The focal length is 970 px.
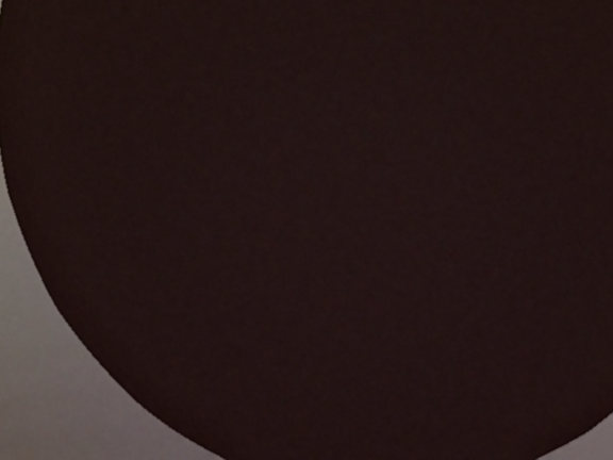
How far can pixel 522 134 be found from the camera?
0.059 ft

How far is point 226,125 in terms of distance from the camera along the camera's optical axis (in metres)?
0.02

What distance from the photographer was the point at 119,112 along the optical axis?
0.02 m

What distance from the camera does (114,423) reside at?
0.058 feet

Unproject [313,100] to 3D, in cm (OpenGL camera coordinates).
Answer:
(0.0, 0.2, -1.8)

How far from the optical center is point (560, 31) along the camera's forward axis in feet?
0.06

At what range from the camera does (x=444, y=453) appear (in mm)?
19

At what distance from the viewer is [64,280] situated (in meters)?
0.02

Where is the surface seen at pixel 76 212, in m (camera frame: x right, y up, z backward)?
(-0.005, 0.000, -0.019)

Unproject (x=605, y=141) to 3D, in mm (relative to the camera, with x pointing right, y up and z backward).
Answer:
(6, 2, -18)

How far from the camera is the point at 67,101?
0.062 ft

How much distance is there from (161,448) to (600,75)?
0.01 metres

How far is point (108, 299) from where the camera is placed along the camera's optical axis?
0.064 ft
